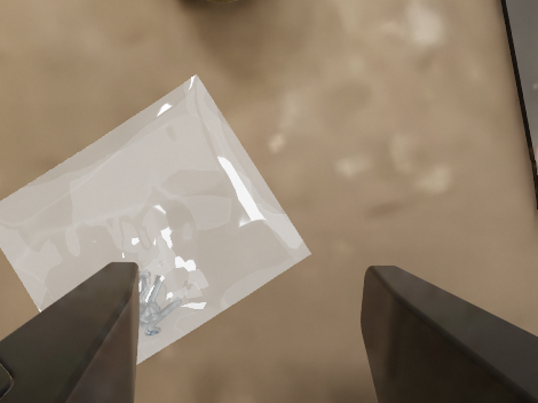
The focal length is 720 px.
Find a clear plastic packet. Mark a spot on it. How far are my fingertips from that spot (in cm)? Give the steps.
Where the fingertips would meet: at (249, 298), depth ~ 10.7 cm
Clear plastic packet: at (126, 204), depth ~ 20.4 cm
Forward = object depth - fingertip depth = 20.4 - 10.7 = 9.7 cm
Right of the fingertips ~ -2.4 cm
Down from the fingertips ~ -0.6 cm
Straight-line distance = sqrt(forward**2 + right**2 + down**2) = sqrt(9.7**2 + (-2.4)**2 + (-0.6)**2) = 10.0 cm
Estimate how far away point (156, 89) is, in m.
0.21
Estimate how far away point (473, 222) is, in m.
0.20
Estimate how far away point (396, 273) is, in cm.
9.9
